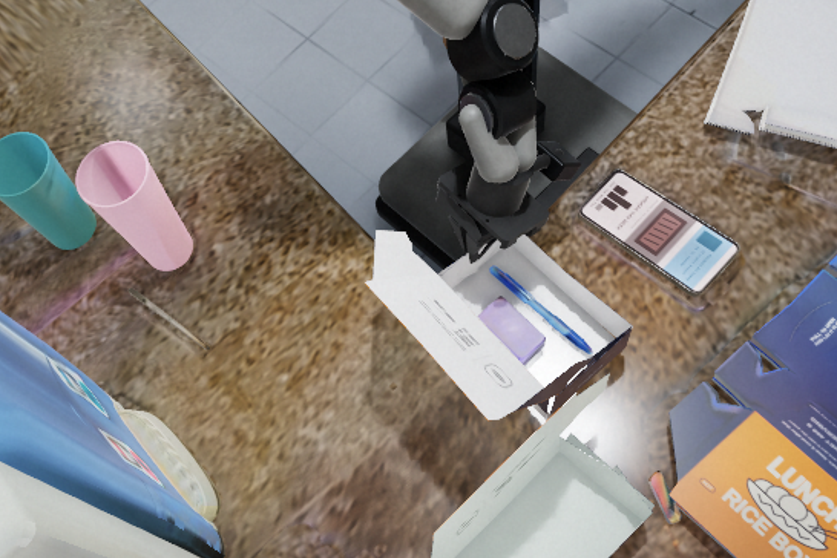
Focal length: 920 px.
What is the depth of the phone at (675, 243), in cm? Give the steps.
Physical size ≈ 16.6 cm
Opposite edges: (595, 190), (720, 273)
Size in the image = √((720 - 595)² + (273 - 190)²) = 150 px
Distance from the camera = focal length × physical size / size in the image = 920 × 16.6 / 150 = 101.8 cm
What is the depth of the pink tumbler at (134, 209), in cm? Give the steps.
Physical size ≈ 7.2 cm
Opposite edges: (116, 229), (160, 182)
Size in the image = √((160 - 116)² + (229 - 182)²) = 64 px
Distance from the camera = focal length × physical size / size in the image = 920 × 7.2 / 64 = 103.5 cm
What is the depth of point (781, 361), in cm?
93.2
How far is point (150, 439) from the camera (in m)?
1.009
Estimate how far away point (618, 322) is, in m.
0.943
